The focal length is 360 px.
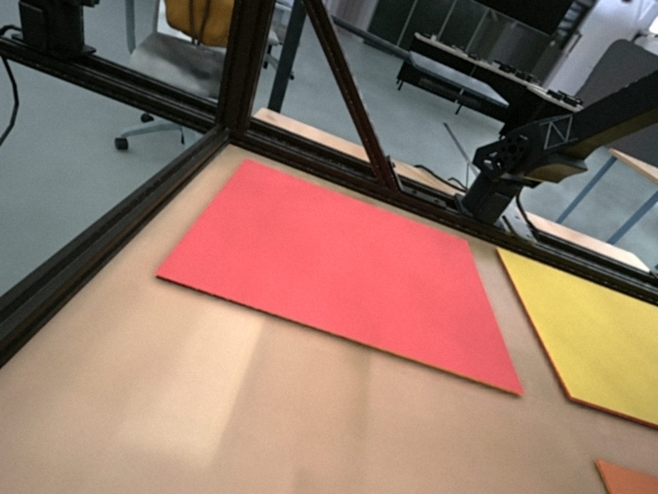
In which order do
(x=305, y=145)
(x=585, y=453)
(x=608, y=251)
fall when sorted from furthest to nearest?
(x=608, y=251) > (x=305, y=145) > (x=585, y=453)

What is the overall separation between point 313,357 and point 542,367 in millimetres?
228

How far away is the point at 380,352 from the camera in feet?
0.941

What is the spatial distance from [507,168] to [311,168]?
0.245 m

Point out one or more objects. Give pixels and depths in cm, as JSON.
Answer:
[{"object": "red paper", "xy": [290, 231], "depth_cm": 36.2}, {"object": "yellow paper", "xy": [595, 318], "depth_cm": 44.1}]

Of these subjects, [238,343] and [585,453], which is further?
[585,453]

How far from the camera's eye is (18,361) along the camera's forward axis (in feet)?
0.635

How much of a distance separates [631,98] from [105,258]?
485 millimetres

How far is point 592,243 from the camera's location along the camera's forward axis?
67.4 cm

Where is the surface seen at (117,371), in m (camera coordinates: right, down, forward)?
(-0.120, 0.071, 0.207)

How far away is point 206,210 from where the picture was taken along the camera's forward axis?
34.1 cm

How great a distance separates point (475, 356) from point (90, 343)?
286mm

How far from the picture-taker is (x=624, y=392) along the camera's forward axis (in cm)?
34.7

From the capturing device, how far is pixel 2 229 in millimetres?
1228

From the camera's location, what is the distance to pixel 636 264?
2.201 feet

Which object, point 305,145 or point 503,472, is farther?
point 305,145

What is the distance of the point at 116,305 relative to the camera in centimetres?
23.9

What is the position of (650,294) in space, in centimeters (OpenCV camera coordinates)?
(47.2, 6.9, 53.5)
